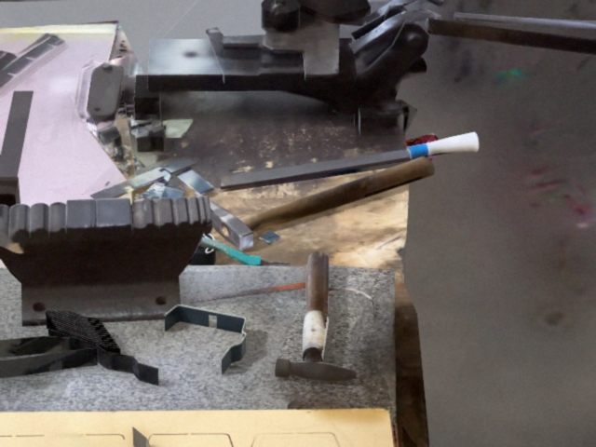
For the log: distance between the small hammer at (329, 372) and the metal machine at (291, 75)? Measured in 3D, the distance from the small hammer at (329, 372) to the metal machine at (291, 75) is 0.67 metres.
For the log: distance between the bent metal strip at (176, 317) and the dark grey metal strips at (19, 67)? Measured in 3D, the distance from the bent metal strip at (176, 317) to the dark grey metal strips at (19, 67) is 0.77 metres.
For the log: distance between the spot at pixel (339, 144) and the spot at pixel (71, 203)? Measured in 3D, the distance from the spot at pixel (339, 144) to the spot at pixel (71, 203) is 0.56 metres.
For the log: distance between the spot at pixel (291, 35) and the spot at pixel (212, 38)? Measured in 3D, the distance from the spot at pixel (291, 35) to the spot at pixel (212, 38) is 0.11 metres.
